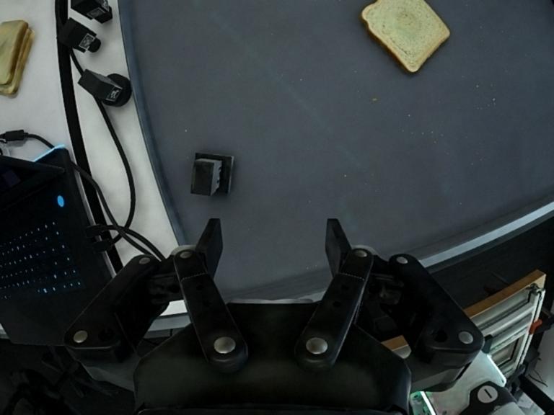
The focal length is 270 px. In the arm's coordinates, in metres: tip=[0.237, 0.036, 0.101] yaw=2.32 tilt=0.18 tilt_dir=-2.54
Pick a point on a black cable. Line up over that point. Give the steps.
Black cable: at (99, 191)
Going straight down, the gripper lands at: (271, 188)
Offset right in the picture ~ -0.216 m
Offset up in the picture ~ 0.006 m
Picture right, in the arm's axes = (cos(yaw), sin(yaw)) = (cos(2.32), sin(2.32)) = (-0.681, 0.732)
Picture up, in the arm's axes = (-sin(yaw), cos(yaw)) = (-0.732, -0.681)
Move = offset right * picture right + offset up * picture up = -0.216 * (-0.681, 0.732) + 0.006 * (-0.732, -0.681) = (0.143, -0.162) m
Goal = tip + move = (0.237, 0.036) + (0.143, -0.162) = (0.380, -0.126) m
Distance to move = sqrt(0.143**2 + (-0.162)**2) = 0.216 m
Lined up before moving (within 0.02 m)? 0.216 >= 0.02, so no
